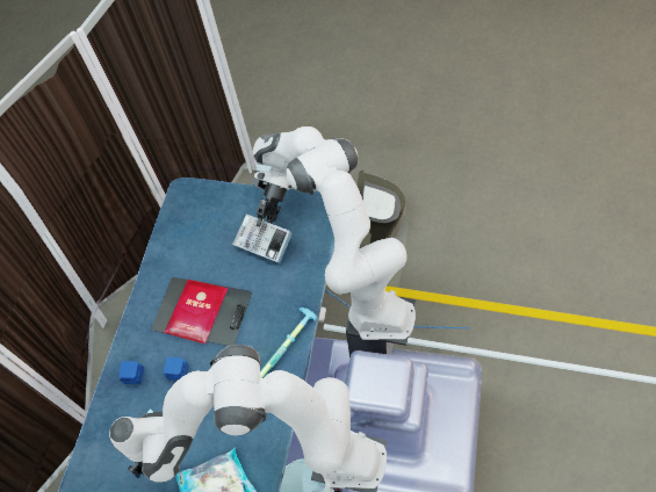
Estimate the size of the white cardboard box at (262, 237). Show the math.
Actual size ≈ 19.4 cm
Endpoints: (239, 228), (286, 247)
Apparent size = √((286 - 239)² + (247 - 228)²) = 51 px
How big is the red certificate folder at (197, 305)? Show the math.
Actual size ≈ 22.3 cm
Endpoints: (184, 338), (207, 283)
Apparent size = √((207 - 184)² + (338 - 283)²) = 60 px
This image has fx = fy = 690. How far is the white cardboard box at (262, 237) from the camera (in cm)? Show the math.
Depth = focal length · actual size / apparent size = 690 · 19.4 / 51 = 262.5 cm
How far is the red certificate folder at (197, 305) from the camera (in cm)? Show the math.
Depth = focal length · actual size / apparent size = 690 · 22.3 / 60 = 256.4 cm
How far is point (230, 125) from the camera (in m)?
3.29
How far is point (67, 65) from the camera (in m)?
2.17
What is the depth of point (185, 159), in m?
3.00
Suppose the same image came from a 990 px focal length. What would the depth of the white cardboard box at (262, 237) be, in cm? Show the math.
Depth = focal length · actual size / apparent size = 990 · 19.4 / 51 = 376.6 cm
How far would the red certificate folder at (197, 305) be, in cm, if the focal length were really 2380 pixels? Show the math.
Depth = focal length · actual size / apparent size = 2380 · 22.3 / 60 = 884.6 cm
